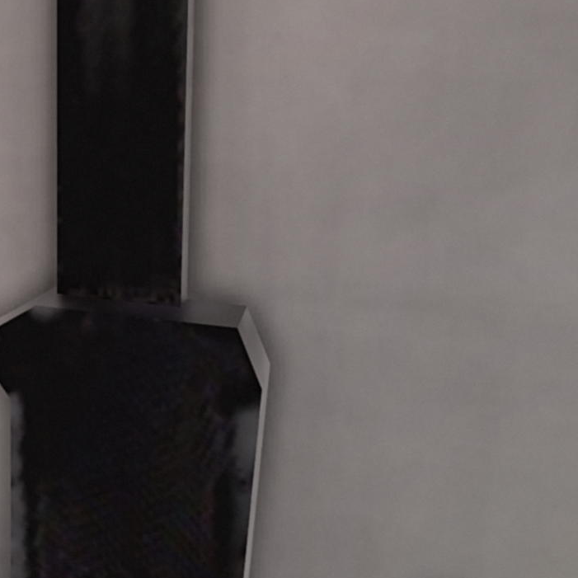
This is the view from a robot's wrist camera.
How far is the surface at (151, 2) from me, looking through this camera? 12.2 cm
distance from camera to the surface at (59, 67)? 12.4 cm
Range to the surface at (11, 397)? 12.9 cm
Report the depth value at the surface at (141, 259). 12.9 cm
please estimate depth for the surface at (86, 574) 13.4 cm
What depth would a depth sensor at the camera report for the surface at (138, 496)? 13.0 cm
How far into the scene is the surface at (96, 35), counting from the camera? 12.3 cm
